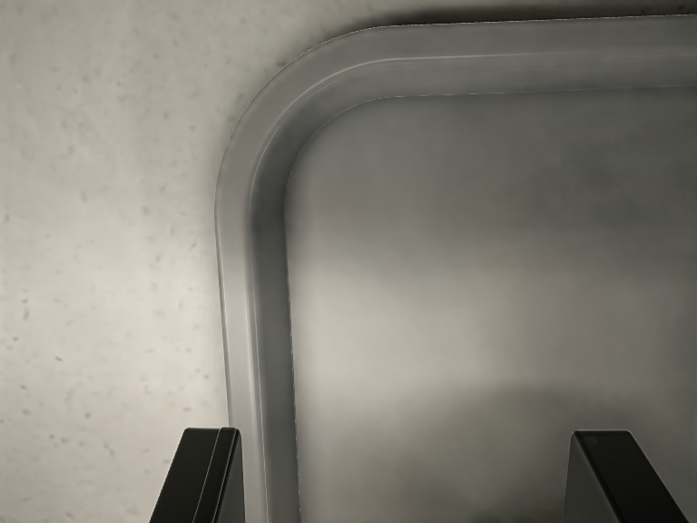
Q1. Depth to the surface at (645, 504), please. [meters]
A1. ~0.089 m

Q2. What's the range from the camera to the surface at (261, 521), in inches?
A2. ~10.7 in

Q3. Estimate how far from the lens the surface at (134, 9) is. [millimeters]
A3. ~256 mm

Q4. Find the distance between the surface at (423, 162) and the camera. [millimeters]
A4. ~262 mm

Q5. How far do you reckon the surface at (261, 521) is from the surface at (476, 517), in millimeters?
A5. ~76 mm

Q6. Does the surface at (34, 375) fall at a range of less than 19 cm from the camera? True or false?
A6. False

